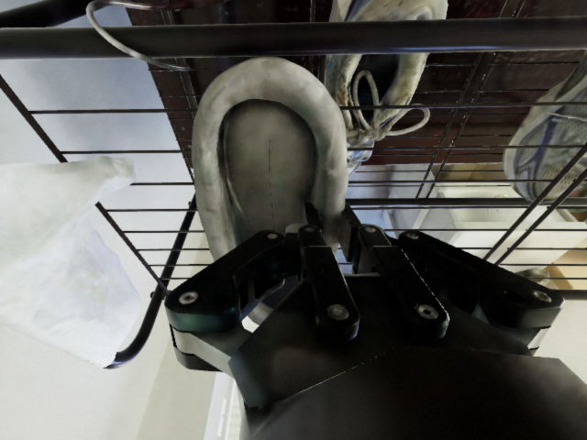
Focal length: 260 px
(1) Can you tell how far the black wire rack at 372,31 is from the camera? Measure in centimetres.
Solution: 13.0 centimetres
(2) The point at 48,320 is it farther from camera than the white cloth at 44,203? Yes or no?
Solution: yes
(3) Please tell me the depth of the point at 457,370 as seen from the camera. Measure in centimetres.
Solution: 3.8 centimetres
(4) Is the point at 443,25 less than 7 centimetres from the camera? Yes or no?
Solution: no
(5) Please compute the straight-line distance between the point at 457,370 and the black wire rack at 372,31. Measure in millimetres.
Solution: 148 millimetres
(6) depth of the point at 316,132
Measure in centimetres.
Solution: 12.4 centimetres
